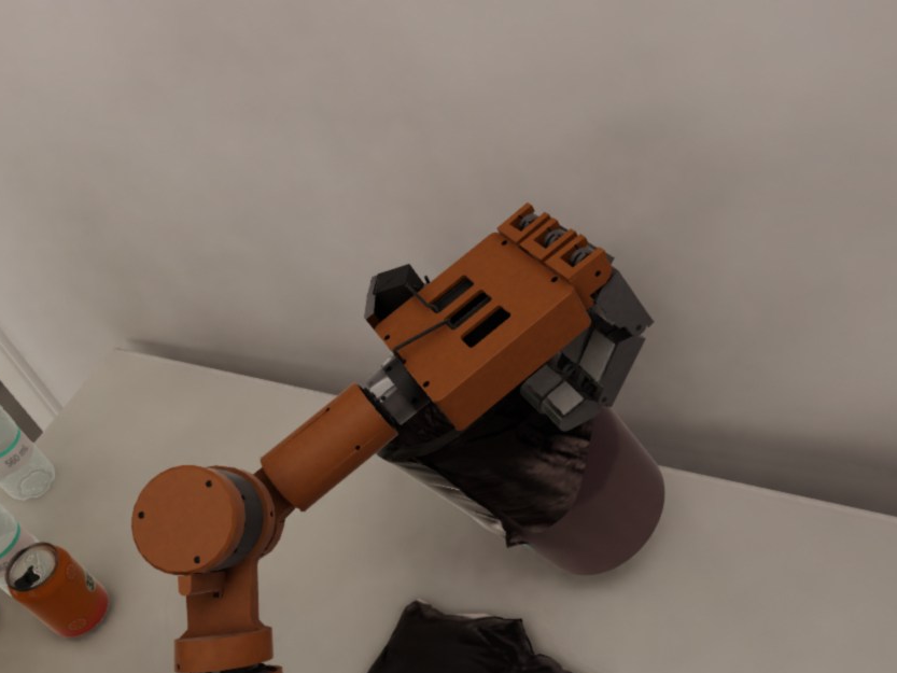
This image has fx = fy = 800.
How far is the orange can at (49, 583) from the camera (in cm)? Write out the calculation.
Physical span ≈ 12.0 cm
Edge pixels: (18, 552), (93, 627)
Apparent span = √((93 − 18)² + (627 − 552)²) = 106 px
Distance = focal length × physical span ÷ apparent span = 800 × 12.0 ÷ 106 = 90.6 cm
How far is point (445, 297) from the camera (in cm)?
61.2
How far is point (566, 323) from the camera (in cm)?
55.1
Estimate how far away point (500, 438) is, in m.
0.677
